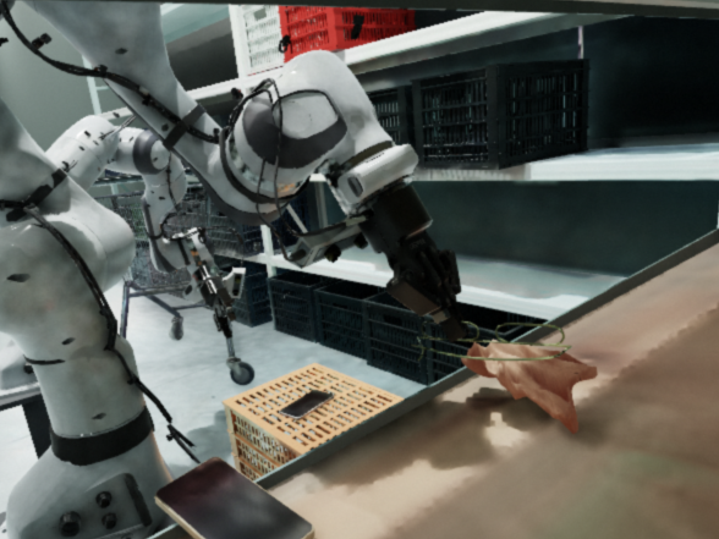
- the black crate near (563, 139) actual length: 1.8 ft
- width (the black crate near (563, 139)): 0.9 ft
